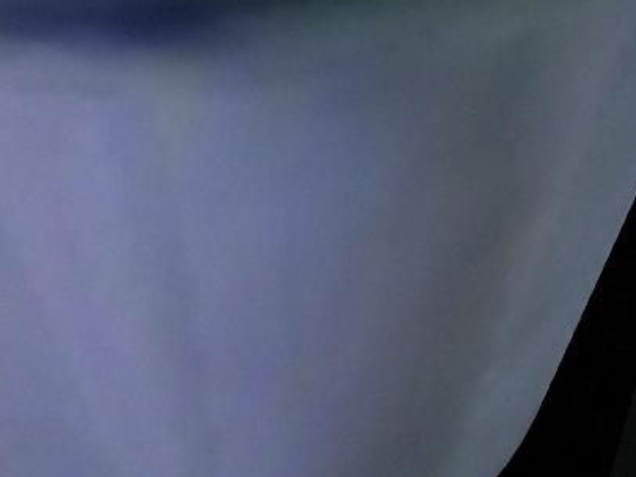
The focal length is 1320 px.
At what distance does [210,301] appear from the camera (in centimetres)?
7.5

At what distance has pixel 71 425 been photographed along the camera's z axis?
3.61 inches

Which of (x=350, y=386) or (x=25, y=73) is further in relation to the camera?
(x=350, y=386)

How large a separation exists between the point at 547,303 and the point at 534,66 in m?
0.03

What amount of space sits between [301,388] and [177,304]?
1.5 centimetres

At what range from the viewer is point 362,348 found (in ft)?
0.28

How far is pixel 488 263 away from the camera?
0.270 ft

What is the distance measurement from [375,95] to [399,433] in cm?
4.3

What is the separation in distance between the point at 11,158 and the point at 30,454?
0.04 meters

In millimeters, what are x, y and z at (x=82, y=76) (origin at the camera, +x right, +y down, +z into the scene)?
(-10, -7, 58)

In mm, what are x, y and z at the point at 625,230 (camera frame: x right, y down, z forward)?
(35, -1, 151)

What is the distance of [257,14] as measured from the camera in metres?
0.05

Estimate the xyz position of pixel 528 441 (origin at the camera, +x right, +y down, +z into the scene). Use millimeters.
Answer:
(22, 21, 137)

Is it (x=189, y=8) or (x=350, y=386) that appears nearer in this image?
(x=189, y=8)

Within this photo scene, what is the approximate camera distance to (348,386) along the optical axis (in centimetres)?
8.8

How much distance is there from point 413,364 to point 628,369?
0.06m

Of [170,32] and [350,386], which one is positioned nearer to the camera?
[170,32]

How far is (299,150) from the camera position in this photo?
6.4 centimetres

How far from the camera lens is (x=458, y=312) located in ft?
0.28

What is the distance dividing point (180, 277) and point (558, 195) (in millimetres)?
24

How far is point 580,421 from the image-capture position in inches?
5.44
